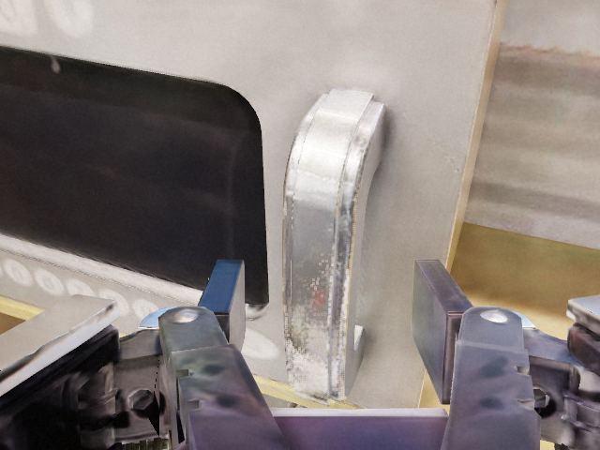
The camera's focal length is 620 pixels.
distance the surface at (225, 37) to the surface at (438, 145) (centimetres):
6.4
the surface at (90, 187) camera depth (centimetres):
23.4
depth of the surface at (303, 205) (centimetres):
14.9
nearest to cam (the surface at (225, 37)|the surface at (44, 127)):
surface at (225, 37)
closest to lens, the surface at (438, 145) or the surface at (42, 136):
surface at (438, 145)
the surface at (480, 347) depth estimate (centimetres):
9.5
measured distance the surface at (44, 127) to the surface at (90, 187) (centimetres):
2.7
